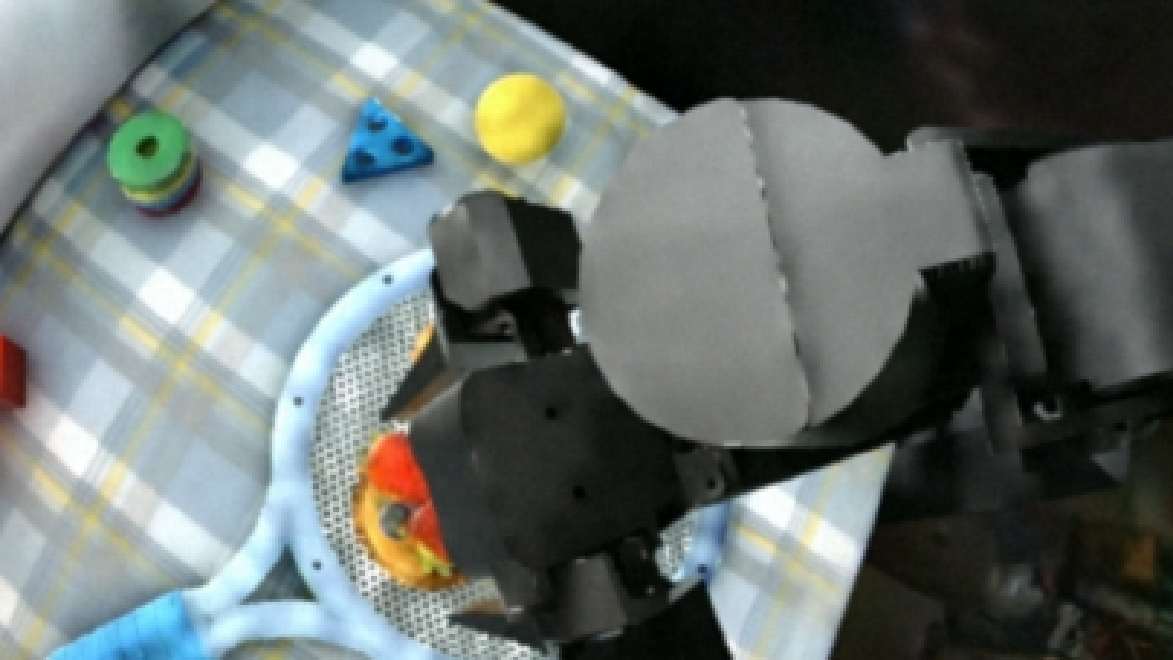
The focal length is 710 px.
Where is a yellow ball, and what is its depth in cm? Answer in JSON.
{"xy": [505, 111], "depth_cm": 34.1}
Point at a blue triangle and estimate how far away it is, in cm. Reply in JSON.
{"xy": [363, 172], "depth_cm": 33.8}
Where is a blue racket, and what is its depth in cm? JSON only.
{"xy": [291, 516], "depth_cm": 27.3}
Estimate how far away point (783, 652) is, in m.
0.362
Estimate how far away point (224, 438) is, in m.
0.285
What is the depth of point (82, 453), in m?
0.252
